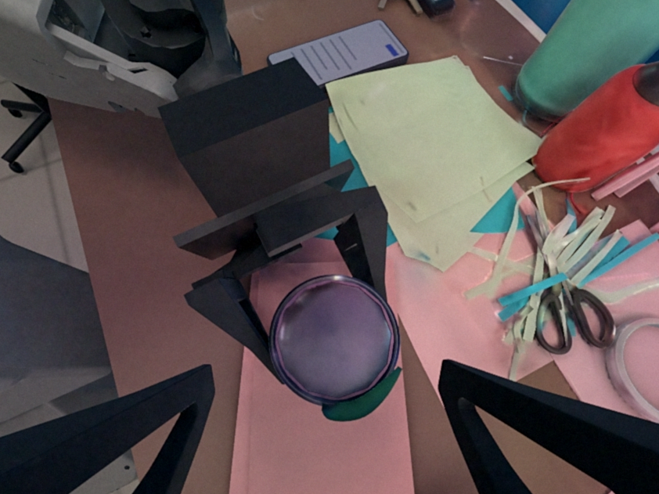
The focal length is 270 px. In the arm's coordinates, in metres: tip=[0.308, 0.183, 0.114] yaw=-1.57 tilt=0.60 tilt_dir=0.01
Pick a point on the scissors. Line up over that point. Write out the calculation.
Scissors: pixel (598, 344)
Spot straight below the gripper: (324, 373)
Gap right in the image ≈ 0.236 m
Gap up in the image ≈ 0.021 m
Image right, in the arm's axes = (cos(yaw), sin(yaw)) = (cos(-1.57), sin(-1.57)) = (0.001, -1.000)
Image up, in the arm's axes = (-sin(yaw), cos(yaw)) = (1.000, 0.001)
Move = gap right × image right + gap up × image up = 0.236 × (0.001, -1.000) + 0.021 × (1.000, 0.001) = (0.021, -0.236) m
New position = tip + move = (0.308, 0.183) + (0.021, -0.236) = (0.329, -0.053) m
Distance to move = √(0.021² + (-0.236)²) = 0.237 m
Already lined up (within 0.02 m)? 0.237 ≥ 0.02, so no
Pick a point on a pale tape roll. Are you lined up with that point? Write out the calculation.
Pale tape roll: pixel (614, 352)
Spot straight below the gripper: (324, 373)
Gap right in the image ≈ 0.246 m
Gap up in the image ≈ 0.013 m
Image right, in the arm's axes = (cos(yaw), sin(yaw)) = (cos(-1.57), sin(-1.57)) = (0.001, -1.000)
Image up, in the arm's axes = (-sin(yaw), cos(yaw)) = (1.000, 0.001)
Move = gap right × image right + gap up × image up = 0.246 × (0.001, -1.000) + 0.013 × (1.000, 0.001) = (0.013, -0.246) m
New position = tip + move = (0.308, 0.183) + (0.013, -0.246) = (0.321, -0.063) m
Distance to move = √(0.013² + (-0.246)²) = 0.246 m
Lined up (within 0.02 m)? 0.246 ≥ 0.02, so no
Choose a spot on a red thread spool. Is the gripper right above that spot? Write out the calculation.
Red thread spool: pixel (588, 129)
Spot straight below the gripper: (324, 373)
Gap right in the image ≈ 0.230 m
Gap up in the image ≈ 0.198 m
Image right, in the arm's axes = (cos(yaw), sin(yaw)) = (cos(-1.57), sin(-1.57)) = (0.001, -1.000)
Image up, in the arm's axes = (-sin(yaw), cos(yaw)) = (1.000, 0.001)
Move = gap right × image right + gap up × image up = 0.230 × (0.001, -1.000) + 0.198 × (1.000, 0.001) = (0.198, -0.230) m
New position = tip + move = (0.308, 0.183) + (0.198, -0.230) = (0.506, -0.047) m
Distance to move = √(0.198² + (-0.230)²) = 0.303 m
Lined up (within 0.02 m)? 0.303 ≥ 0.02, so no
